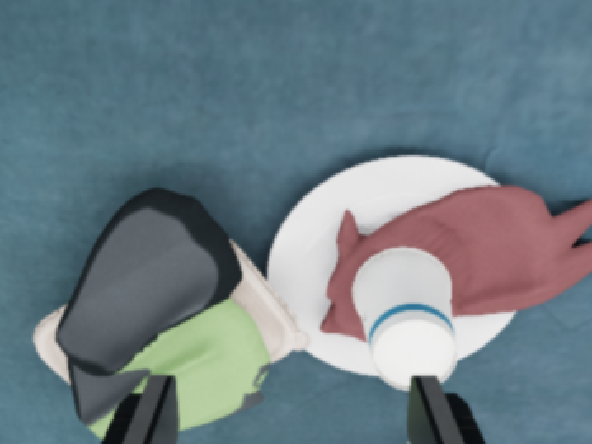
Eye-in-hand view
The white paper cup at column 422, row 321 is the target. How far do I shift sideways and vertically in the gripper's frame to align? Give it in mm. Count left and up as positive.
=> (-77, -65)
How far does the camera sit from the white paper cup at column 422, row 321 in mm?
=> 362
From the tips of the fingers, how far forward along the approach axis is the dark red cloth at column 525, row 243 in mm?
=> 262
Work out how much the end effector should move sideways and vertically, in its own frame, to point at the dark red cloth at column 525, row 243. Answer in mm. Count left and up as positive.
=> (-168, -53)
